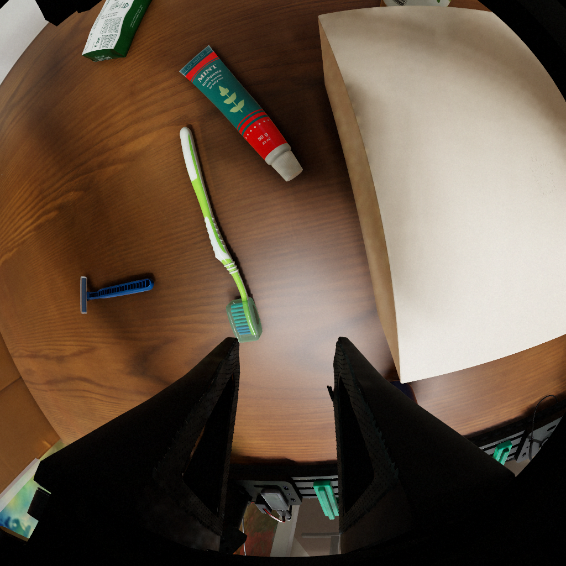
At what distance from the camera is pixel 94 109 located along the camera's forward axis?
0.202 meters

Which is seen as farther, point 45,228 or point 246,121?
point 45,228

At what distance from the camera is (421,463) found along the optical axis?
3.4cm

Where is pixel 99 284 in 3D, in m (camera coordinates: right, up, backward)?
(-0.211, -0.002, -0.263)

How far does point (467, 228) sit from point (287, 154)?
0.413 ft

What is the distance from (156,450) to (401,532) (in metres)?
0.042

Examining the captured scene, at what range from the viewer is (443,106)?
0.086 meters

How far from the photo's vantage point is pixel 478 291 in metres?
0.106

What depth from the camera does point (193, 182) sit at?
197 mm

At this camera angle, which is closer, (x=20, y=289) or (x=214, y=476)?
(x=214, y=476)

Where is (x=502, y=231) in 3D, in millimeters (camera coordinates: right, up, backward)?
(102, 24, -96)

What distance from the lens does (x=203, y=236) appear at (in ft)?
0.731

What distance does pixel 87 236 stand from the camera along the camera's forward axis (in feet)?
0.812

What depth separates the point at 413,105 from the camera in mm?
89

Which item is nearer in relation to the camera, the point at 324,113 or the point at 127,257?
the point at 324,113

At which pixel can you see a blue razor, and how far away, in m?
[123, 291], 0.244 m

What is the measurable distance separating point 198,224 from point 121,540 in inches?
9.04

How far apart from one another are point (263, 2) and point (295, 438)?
0.444 meters
